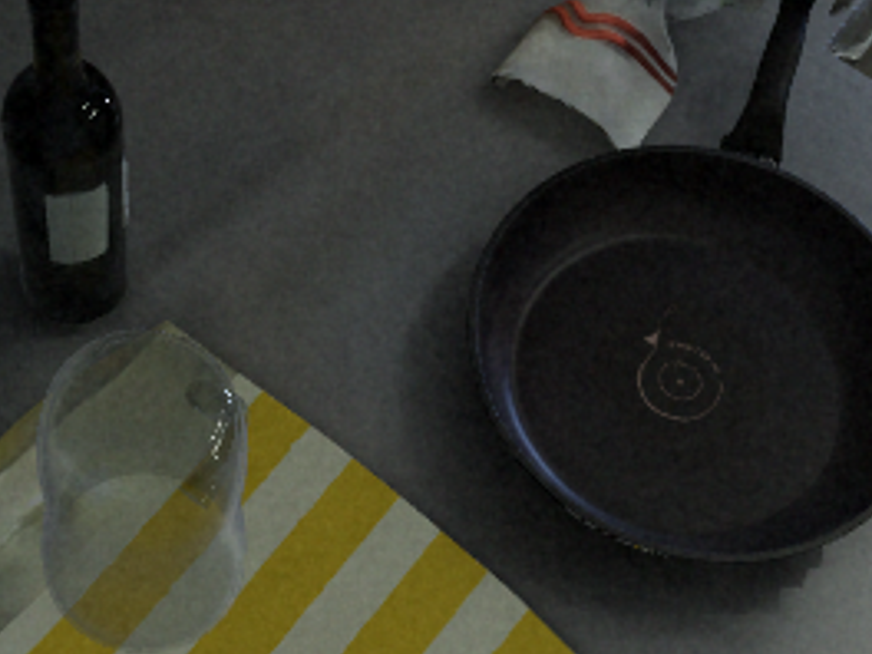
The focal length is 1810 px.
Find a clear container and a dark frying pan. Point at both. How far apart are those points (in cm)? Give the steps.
Clear container: pixel (176, 454), depth ≈ 95.5 cm
Dark frying pan: pixel (668, 348), depth ≈ 125.5 cm
Offset across the image ≈ 33.3 cm
Depth offset = 125.5 - 95.5 = 30.0 cm
Distance = √(offset across the image² + depth offset²) = √(33.3² + 30.0²) = 44.8 cm
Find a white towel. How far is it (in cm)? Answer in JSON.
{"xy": [635, 61], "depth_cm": 132.5}
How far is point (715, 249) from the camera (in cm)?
128.9
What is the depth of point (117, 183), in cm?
111.1
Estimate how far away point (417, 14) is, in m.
1.36
